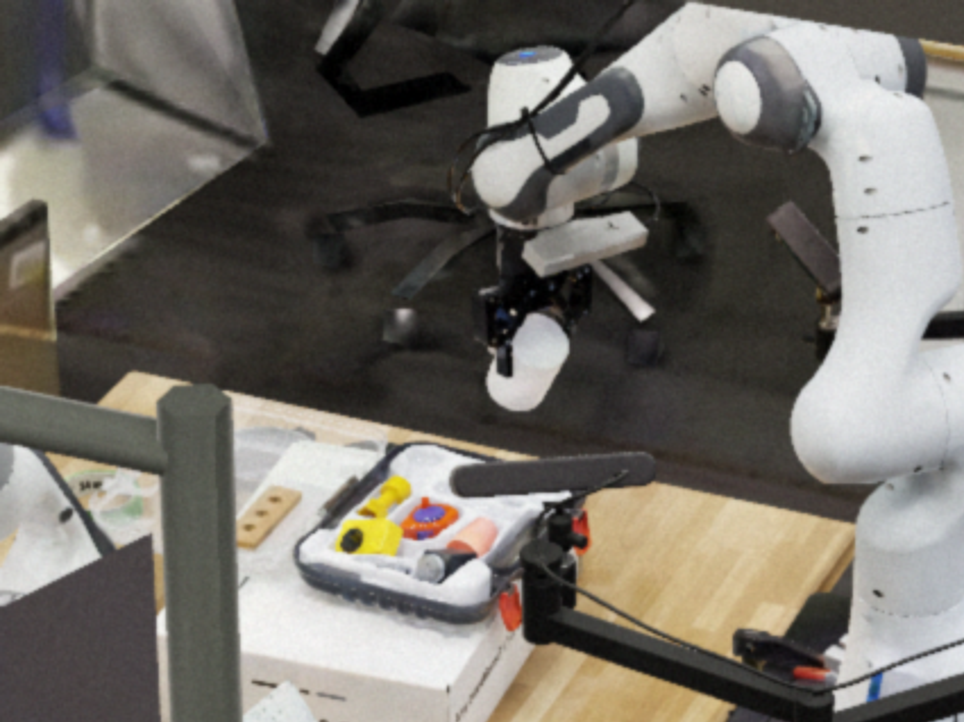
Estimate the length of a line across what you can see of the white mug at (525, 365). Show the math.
Physical span ≈ 10.7 cm
Endpoints: (501, 406), (553, 320)
Span in pixels = √((553 − 501)² + (406 − 320)²) = 100 px
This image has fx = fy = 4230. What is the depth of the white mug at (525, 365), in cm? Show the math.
Distance from the camera = focal length × physical span ÷ span in pixels = 4230 × 10.7 ÷ 100 = 452.6 cm
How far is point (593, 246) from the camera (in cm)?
434.6
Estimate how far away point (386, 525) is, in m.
4.359
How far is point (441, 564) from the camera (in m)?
4.313
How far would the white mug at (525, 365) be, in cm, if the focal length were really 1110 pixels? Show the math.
Distance from the camera = focal length × physical span ÷ span in pixels = 1110 × 10.7 ÷ 100 = 118.8 cm
